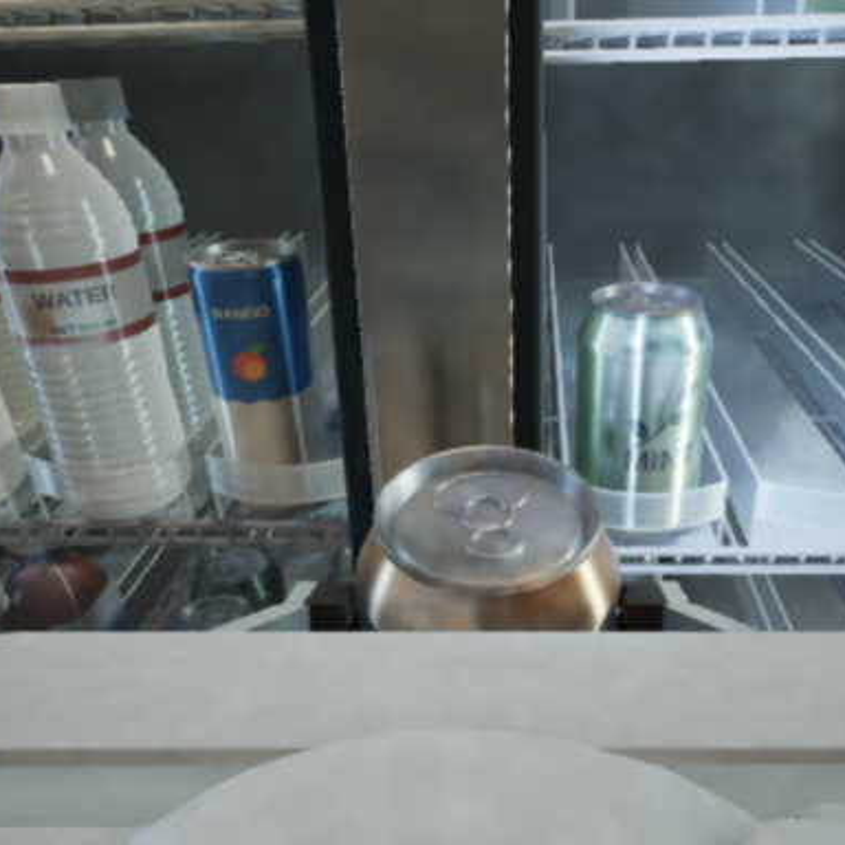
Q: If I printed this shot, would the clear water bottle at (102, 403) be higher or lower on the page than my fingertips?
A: higher
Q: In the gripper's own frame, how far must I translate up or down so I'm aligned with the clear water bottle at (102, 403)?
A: 1.0 in up
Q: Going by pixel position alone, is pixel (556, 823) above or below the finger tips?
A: below
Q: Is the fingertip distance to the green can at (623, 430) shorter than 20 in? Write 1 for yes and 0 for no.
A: 1
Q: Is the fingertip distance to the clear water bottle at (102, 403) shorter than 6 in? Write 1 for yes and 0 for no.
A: 0
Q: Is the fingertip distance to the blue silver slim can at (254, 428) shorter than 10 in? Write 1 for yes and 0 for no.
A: 1
